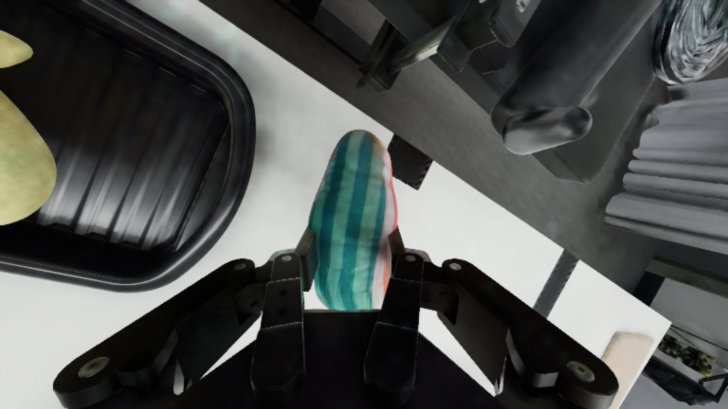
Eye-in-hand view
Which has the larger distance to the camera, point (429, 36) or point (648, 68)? point (648, 68)
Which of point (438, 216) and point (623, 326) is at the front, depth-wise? point (438, 216)
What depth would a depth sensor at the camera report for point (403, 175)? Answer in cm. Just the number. 23.3
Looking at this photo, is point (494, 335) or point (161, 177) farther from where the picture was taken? point (161, 177)
